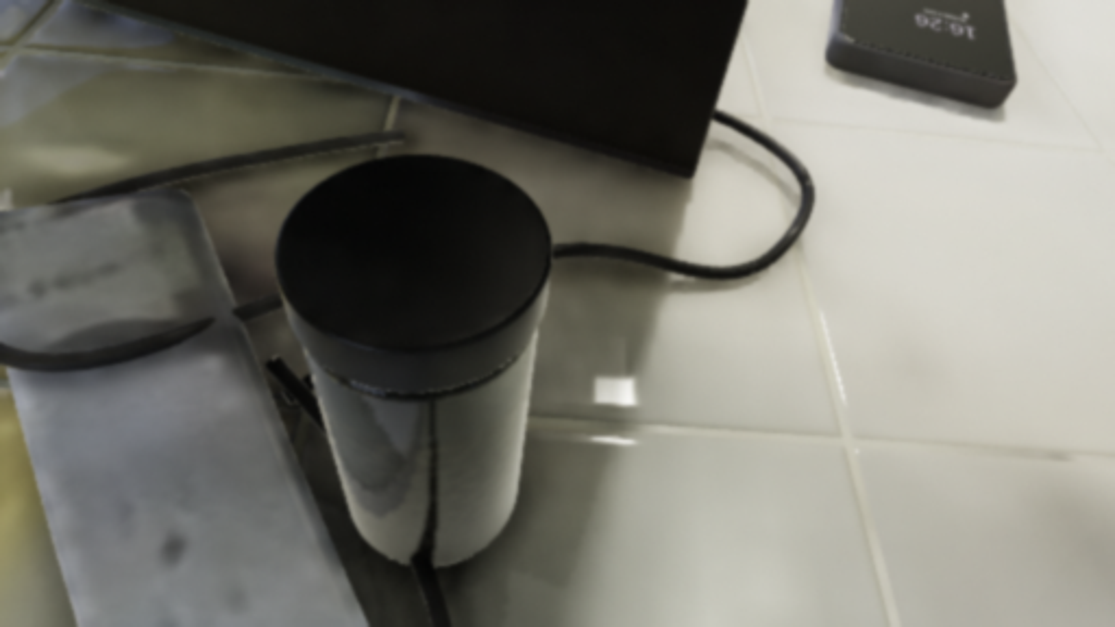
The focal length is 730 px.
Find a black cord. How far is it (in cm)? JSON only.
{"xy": [275, 157], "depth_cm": 25.9}
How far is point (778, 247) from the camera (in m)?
0.254
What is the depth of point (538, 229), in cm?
12.2
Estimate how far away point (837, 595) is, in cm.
18.1
